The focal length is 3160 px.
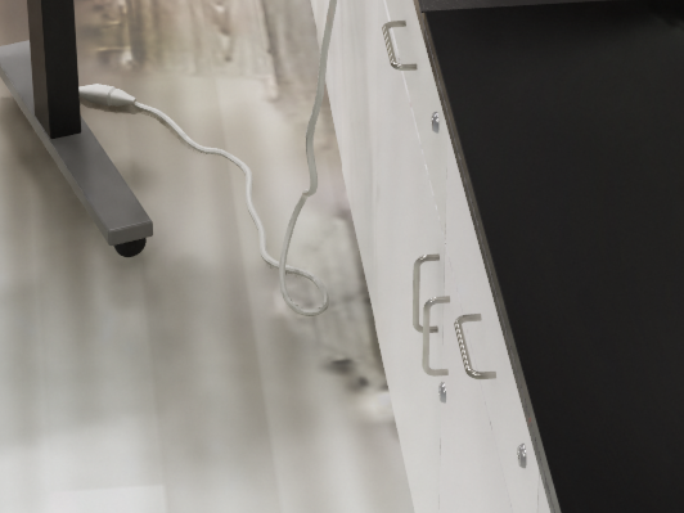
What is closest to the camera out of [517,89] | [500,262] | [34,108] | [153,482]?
[500,262]

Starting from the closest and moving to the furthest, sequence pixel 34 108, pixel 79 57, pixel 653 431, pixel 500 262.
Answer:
pixel 653 431 → pixel 500 262 → pixel 34 108 → pixel 79 57

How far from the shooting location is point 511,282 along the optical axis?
312.9cm

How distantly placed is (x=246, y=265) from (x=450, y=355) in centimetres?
107.5

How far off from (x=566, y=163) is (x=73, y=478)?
3.717 ft

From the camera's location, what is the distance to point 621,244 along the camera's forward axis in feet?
10.45

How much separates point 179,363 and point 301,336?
0.18 meters

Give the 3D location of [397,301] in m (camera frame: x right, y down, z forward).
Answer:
(0.072, 0.058, 4.059)

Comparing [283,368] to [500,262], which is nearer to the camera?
[500,262]

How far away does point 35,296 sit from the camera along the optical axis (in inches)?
178.67

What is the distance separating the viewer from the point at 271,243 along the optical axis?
465.0 centimetres

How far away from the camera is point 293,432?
168.30 inches

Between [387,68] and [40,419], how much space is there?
720 millimetres

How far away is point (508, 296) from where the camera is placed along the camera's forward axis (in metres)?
3.11

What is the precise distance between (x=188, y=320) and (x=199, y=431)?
0.26m

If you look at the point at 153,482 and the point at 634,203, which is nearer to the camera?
the point at 634,203

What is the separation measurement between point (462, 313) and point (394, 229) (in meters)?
0.62

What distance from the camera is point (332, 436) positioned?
4268 millimetres

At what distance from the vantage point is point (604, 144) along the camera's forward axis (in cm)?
333.9

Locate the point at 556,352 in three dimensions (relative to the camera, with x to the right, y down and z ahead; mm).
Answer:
(205, 93, 3032)

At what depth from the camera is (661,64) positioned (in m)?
3.47

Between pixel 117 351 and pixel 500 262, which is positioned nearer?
pixel 500 262

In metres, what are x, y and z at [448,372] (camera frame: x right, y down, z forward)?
(0.121, 0.132, 3.594)
